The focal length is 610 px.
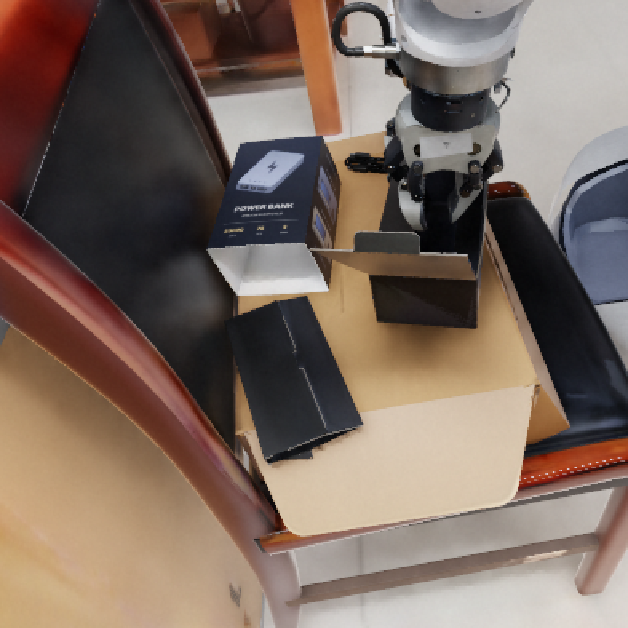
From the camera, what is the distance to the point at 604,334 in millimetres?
661

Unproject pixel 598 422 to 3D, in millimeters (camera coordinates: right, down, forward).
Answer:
(280, 107, 595)

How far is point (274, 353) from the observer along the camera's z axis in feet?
1.882

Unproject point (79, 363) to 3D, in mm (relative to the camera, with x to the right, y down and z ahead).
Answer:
(-136, 28, 362)

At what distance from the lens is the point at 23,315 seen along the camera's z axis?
1.070ft

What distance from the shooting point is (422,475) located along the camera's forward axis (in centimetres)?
51.0

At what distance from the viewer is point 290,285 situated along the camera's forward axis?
64.2cm

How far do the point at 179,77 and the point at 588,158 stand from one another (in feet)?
2.312

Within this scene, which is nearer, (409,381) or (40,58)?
(40,58)

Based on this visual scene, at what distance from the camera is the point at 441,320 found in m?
0.565

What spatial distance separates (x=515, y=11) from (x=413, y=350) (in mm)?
300

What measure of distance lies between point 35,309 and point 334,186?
43.8cm

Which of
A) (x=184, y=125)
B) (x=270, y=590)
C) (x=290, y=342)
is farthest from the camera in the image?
(x=270, y=590)

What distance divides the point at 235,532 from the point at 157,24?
509mm

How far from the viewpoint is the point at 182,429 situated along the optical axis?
1.421 ft

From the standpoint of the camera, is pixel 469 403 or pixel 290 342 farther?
pixel 290 342

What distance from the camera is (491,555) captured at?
30.27 inches
